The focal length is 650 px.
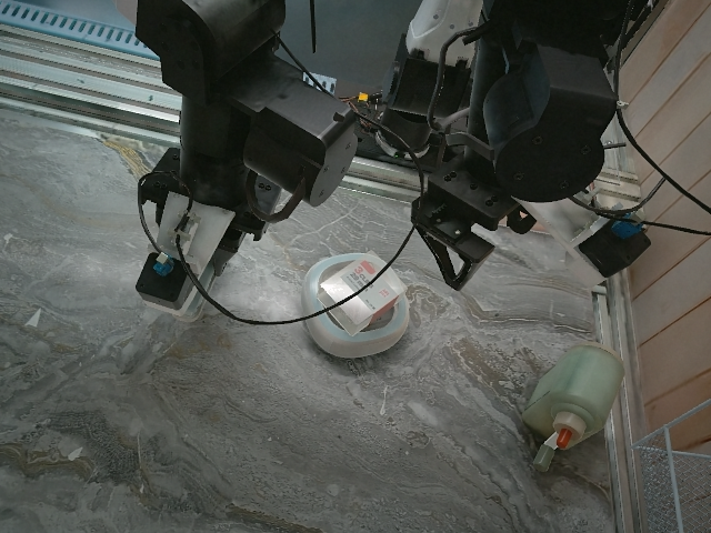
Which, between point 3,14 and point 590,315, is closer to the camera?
point 590,315

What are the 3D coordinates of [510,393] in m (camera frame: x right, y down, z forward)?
(0.154, 0.126, 0.643)

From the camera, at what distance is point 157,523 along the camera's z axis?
20.35 inches

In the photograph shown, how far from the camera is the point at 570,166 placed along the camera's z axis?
1.173 feet

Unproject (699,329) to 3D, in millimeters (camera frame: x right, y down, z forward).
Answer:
(354, 65, 666)

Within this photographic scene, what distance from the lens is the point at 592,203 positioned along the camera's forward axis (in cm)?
43.2

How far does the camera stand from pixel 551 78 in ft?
1.092

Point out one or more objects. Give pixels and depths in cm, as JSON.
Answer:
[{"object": "pale green pencil sharpener", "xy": [581, 406], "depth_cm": 55.9}, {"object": "white wire basket", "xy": [670, 460], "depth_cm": 44.0}, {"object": "white alarm clock", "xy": [386, 335], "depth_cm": 61.0}]

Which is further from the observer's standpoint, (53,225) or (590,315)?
(590,315)

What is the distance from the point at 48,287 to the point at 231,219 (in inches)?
8.55

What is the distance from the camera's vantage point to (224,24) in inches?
14.98

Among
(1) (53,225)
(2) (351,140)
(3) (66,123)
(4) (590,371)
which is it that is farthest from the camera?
(3) (66,123)

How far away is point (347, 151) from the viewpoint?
0.454 metres

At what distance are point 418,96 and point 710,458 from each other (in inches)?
16.29

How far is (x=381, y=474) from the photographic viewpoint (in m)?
0.575

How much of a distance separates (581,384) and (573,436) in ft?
0.150

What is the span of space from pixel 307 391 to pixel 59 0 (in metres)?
0.576

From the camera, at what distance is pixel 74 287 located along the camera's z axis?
0.605 meters
